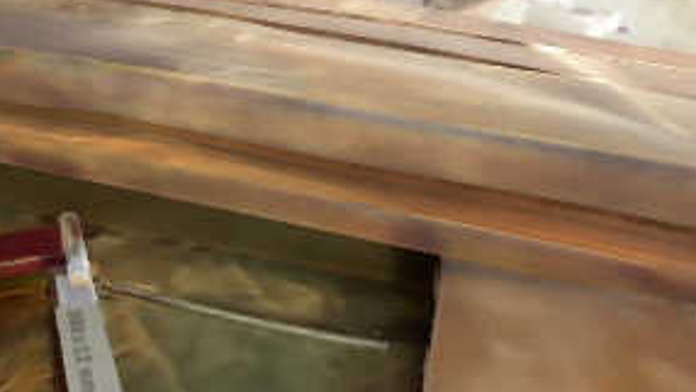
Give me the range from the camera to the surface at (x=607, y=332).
About 20.5 cm

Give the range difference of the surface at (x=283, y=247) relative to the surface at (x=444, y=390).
About 8.2 cm

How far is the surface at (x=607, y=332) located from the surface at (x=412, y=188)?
About 7.9 cm

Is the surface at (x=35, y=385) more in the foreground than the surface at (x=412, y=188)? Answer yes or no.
Yes

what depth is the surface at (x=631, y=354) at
About 19.7 cm

